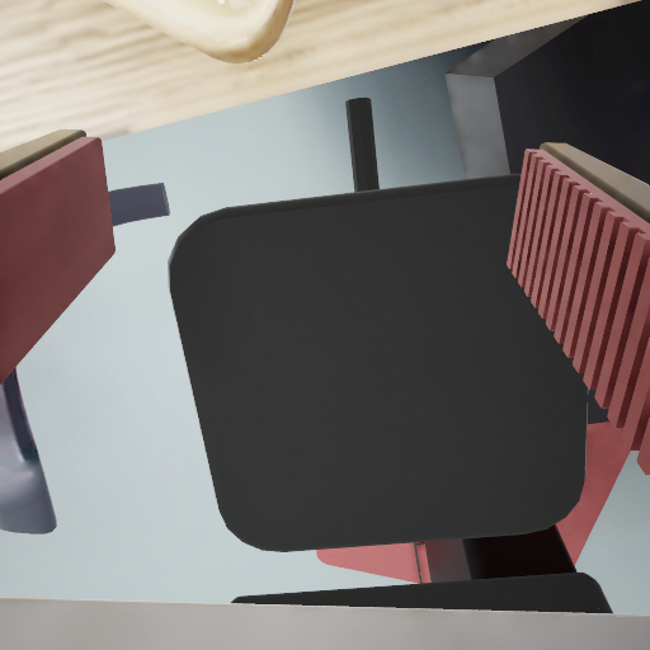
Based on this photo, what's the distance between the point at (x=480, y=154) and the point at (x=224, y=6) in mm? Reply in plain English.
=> It comes to 637 mm.
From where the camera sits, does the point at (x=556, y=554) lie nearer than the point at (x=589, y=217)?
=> no
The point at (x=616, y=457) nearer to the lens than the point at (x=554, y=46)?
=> no
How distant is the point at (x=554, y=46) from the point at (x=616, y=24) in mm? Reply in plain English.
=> Straight line: 57 mm.
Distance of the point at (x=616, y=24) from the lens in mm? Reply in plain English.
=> The camera is 587 mm from the point at (x=616, y=24).
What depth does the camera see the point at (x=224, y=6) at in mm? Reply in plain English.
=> 193 mm or so.
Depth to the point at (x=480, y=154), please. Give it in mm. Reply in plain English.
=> 781 mm.
